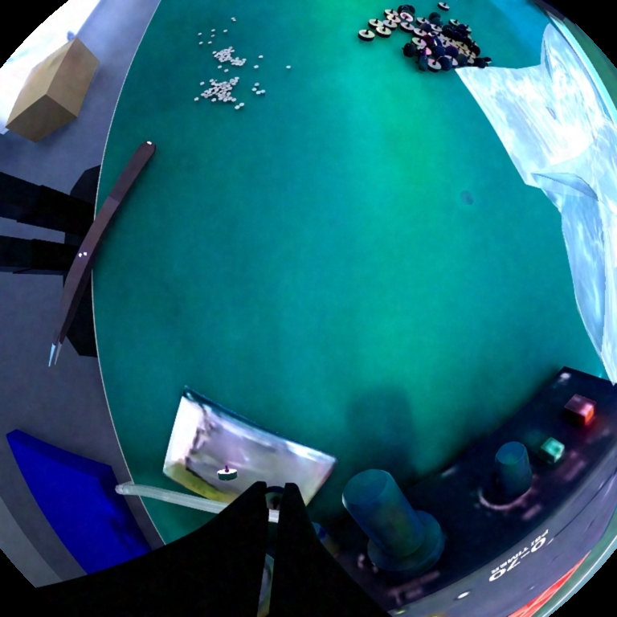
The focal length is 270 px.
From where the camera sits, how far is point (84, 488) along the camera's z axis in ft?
2.620

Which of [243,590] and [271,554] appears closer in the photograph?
[243,590]

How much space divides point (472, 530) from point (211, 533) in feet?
0.294

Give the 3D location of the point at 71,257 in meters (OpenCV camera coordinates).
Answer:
(-0.444, -0.095, 0.359)

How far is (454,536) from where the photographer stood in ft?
0.206

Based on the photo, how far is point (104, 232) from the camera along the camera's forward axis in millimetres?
92

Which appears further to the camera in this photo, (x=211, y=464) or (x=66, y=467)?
(x=66, y=467)

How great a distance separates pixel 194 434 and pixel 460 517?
0.374 ft

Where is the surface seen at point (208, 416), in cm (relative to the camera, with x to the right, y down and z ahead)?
(-4.1, 4.4, 9.8)

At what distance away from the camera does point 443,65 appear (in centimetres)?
8.6

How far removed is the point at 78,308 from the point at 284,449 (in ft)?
2.852

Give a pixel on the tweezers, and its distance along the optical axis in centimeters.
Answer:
(83, 263), 8.8 centimeters

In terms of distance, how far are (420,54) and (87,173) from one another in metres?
0.971

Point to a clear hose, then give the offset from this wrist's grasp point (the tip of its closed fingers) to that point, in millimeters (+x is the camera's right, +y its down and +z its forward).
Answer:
(125, 490), offset (-85, 36, 25)

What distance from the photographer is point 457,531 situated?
0.064 metres

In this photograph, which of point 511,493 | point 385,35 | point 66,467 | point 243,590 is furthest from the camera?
point 66,467

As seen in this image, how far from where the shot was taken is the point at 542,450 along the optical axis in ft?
0.219

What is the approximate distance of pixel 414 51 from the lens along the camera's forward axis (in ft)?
0.282

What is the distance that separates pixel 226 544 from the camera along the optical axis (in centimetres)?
3.2
